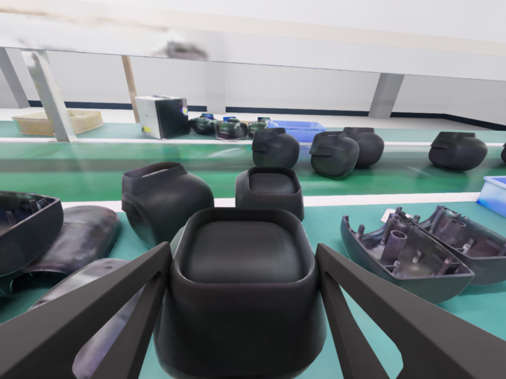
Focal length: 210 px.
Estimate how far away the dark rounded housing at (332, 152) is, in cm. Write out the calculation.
Actual span ≈ 12.3 cm
Edge pixels: (311, 145), (356, 160)
Span in the image = √((356 − 311)² + (160 − 145)²) = 47 px
Distance from the camera = focal length × actual span ÷ span in the image = 210 × 12.3 ÷ 47 = 55.0 cm
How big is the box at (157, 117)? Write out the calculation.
Actual span ≈ 18.5 cm
Edge pixels: (139, 119), (187, 114)
Span in the image = √((187 − 139)² + (119 − 114)²) = 48 px
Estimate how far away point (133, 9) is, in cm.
57.2
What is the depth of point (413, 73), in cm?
74.3
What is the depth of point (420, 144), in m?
0.90
